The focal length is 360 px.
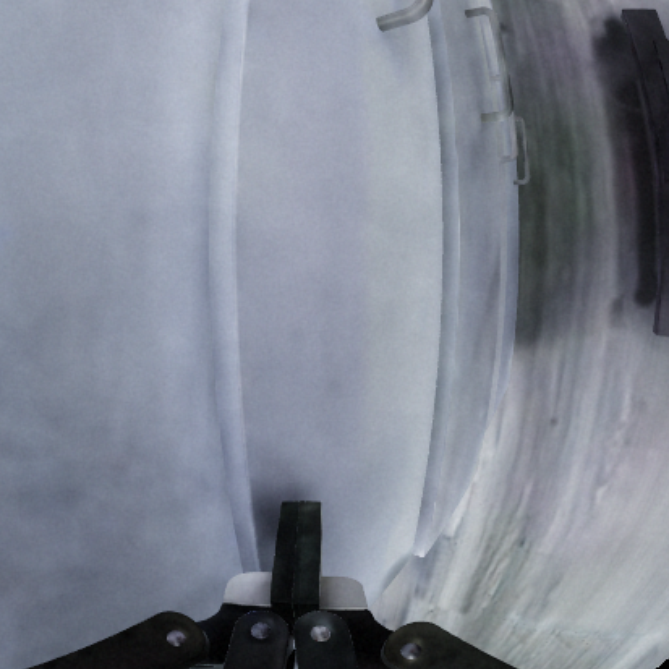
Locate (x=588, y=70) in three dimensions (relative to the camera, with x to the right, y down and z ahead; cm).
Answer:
(50.1, -46.8, 42.5)

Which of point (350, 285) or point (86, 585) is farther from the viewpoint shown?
point (350, 285)

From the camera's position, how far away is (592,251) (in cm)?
52.8

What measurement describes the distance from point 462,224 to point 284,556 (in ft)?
0.588

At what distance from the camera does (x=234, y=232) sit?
77 millimetres

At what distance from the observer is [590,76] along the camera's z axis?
1.405ft

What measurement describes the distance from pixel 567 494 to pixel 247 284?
0.848 m

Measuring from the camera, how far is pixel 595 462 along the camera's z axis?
58.4cm

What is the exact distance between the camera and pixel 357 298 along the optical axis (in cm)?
12.3

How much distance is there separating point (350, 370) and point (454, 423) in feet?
0.424

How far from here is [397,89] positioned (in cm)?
12.9

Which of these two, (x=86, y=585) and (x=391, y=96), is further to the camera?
(x=391, y=96)

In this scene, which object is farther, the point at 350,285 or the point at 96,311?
the point at 350,285

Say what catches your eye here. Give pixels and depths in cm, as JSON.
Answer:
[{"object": "drawer", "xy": [470, 368], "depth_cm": 23.6}]

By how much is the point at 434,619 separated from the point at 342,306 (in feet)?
4.207

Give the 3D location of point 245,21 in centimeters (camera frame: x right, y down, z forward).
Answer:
(-2.3, -7.8, 6.4)

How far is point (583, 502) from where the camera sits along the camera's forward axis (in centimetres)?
60.6

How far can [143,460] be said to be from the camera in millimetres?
77
